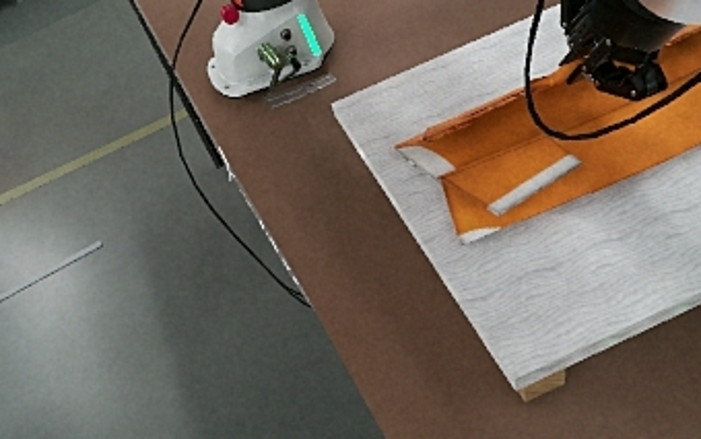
The surface at x=576, y=102 appears at a camera distance of 0.7m.
The surface at x=40, y=435 is at a depth of 1.5m.
Looking through the camera, the board @ x=638, y=260 is about 0.5m away.
The 3D distance between the surface at x=145, y=306 and the board @ x=638, y=260 comes to 1.4m.
